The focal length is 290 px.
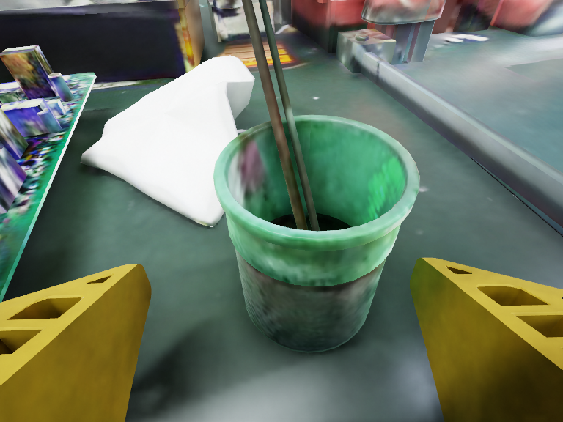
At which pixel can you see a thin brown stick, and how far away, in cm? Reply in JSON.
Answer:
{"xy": [261, 51], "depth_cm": 9.0}

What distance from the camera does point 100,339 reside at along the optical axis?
2.72 inches

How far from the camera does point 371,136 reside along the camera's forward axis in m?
0.093

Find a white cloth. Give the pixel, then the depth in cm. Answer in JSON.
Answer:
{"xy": [190, 121], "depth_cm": 19.6}

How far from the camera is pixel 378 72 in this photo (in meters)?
0.280

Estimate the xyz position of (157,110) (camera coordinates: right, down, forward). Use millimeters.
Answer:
(-89, -72, 205)

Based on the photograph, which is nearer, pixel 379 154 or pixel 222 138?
pixel 379 154

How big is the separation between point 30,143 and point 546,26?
566mm

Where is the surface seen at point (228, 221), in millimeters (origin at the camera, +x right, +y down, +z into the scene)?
(-15, 3, 83)

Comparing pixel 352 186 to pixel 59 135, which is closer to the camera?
pixel 352 186

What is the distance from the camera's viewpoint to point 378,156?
0.094 meters

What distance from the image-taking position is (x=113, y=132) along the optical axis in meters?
0.199

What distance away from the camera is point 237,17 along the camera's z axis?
0.391 metres

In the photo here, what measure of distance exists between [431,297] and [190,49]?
322mm

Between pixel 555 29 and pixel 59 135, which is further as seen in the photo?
pixel 555 29

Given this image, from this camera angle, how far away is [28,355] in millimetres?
50

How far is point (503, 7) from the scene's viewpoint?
0.398 meters

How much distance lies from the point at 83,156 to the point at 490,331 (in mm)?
234

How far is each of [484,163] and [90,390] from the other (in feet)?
0.747
